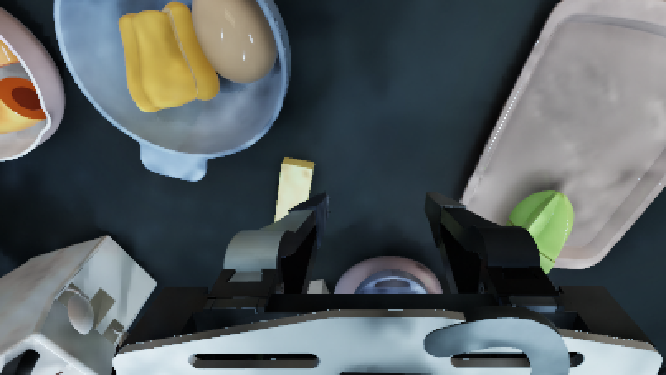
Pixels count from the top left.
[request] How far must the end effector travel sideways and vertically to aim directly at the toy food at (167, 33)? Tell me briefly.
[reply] Adjust 12 centimetres left and 9 centimetres up.
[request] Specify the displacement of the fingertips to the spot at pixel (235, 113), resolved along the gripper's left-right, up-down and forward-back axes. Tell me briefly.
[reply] About 10 centimetres left, 4 centimetres up and 5 centimetres forward.
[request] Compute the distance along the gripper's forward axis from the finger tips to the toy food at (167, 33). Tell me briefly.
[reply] 3 centimetres from the fingertips.
